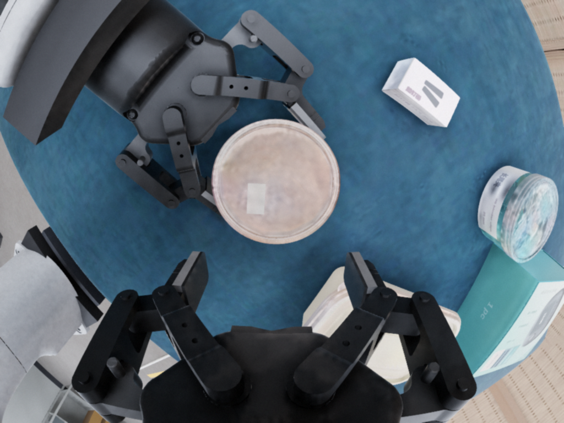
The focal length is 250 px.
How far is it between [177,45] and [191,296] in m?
0.132

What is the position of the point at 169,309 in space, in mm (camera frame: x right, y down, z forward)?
(-47, 41, 92)

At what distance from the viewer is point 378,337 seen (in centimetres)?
10.0

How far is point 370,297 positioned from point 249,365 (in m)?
0.060

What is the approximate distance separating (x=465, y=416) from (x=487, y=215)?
109.7 centimetres

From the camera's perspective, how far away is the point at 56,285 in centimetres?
23.4

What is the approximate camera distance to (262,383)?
64 mm

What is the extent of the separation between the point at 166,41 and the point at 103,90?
0.147 feet

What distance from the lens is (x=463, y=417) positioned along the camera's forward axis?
1.971 ft

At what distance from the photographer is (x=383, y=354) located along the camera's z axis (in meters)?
0.213

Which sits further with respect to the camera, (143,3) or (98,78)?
(98,78)

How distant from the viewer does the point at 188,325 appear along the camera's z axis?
0.259 feet

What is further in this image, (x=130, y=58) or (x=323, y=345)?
(x=130, y=58)

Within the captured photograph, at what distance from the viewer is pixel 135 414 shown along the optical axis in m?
0.054

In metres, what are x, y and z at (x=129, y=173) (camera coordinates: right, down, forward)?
(-0.107, -0.027, 0.152)

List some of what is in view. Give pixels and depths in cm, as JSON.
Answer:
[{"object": "small white box", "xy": [432, 106], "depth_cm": 17.0}, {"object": "clear round jar", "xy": [493, 196], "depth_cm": 20.3}]

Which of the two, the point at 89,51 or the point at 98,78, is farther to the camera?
the point at 98,78

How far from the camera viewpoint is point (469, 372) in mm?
55
